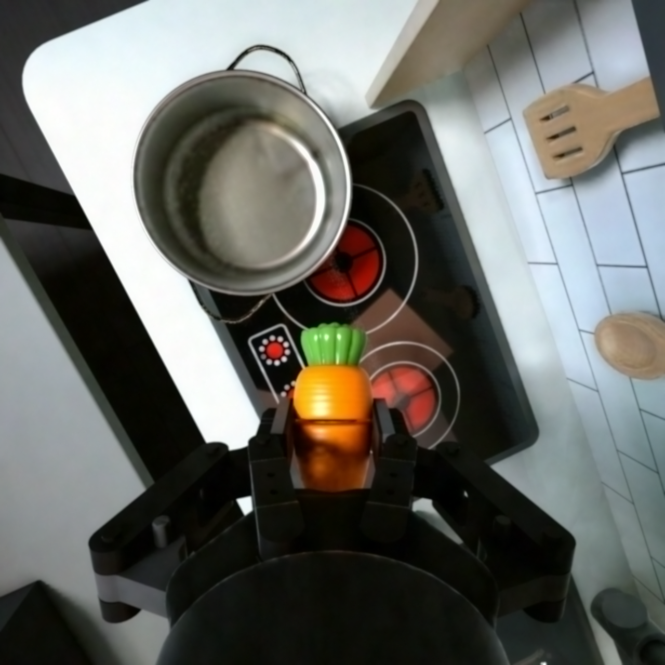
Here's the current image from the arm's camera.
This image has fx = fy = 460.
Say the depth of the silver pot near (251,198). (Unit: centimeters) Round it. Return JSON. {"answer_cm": 31}
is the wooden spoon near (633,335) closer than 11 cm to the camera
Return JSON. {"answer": false}
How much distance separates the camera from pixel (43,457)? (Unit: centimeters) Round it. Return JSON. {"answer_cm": 44}
